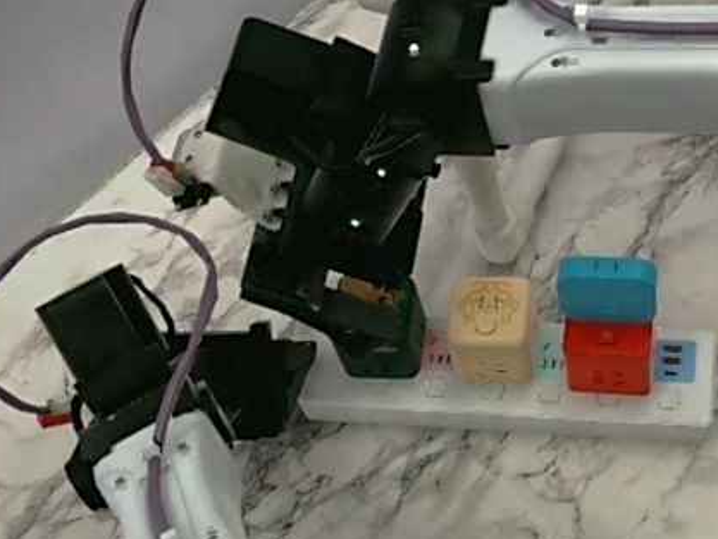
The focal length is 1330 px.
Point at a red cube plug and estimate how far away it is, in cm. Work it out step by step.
Position in the image: (589, 345)
Edge pixels: (563, 356), (653, 356)
Span in the image = 653 − 563 = 90 px
Real span ≈ 6.1 cm
Depth = focal length × real span / span in the image = 1330 × 6.1 / 90 = 90.1 cm
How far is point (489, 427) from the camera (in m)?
0.97
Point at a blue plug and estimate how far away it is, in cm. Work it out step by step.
Position in the image: (617, 276)
Edge pixels: (556, 287), (657, 291)
Span in the image = √((657 − 556)² + (291 − 287)²) = 101 px
Real span ≈ 6.6 cm
Depth = focal length × real span / span in the image = 1330 × 6.6 / 101 = 86.9 cm
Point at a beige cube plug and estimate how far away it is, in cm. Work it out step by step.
Position in the image: (476, 324)
Edge pixels: (492, 277), (492, 383)
Span in the image = 383 − 277 = 106 px
Real span ≈ 7.7 cm
Depth = focal length × real span / span in the image = 1330 × 7.7 / 106 = 96.6 cm
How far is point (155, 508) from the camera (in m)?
0.60
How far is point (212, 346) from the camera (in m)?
0.88
